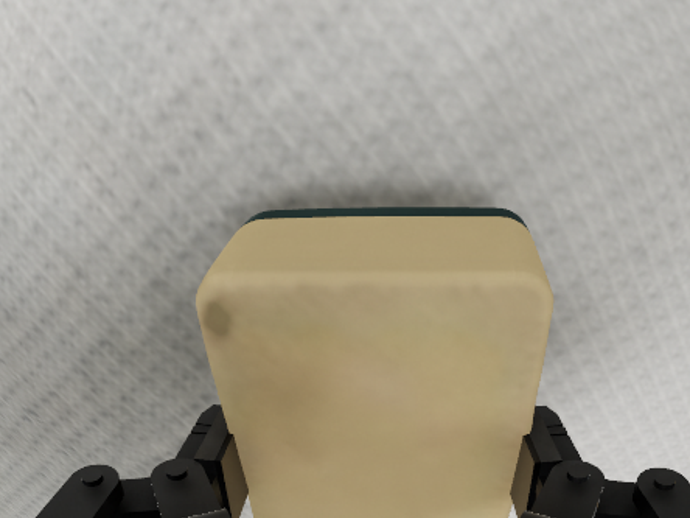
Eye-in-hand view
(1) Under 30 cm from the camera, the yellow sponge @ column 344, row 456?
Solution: yes
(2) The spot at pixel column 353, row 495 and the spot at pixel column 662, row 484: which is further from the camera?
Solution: The spot at pixel column 353, row 495 is the more distant one.
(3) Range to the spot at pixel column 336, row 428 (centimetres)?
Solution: Close to 12.1 cm.
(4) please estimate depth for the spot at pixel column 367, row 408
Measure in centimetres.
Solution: Maybe 11.8 cm.
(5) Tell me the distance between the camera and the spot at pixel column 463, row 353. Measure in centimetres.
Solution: Somewhere near 10.9 cm.
